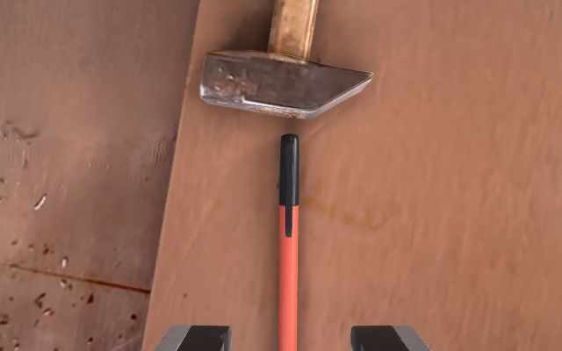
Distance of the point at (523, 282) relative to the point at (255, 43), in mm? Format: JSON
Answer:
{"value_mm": 187}
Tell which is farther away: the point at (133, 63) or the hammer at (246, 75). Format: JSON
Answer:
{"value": "point at (133, 63)"}
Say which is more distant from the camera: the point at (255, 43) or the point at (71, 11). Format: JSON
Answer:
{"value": "point at (71, 11)"}
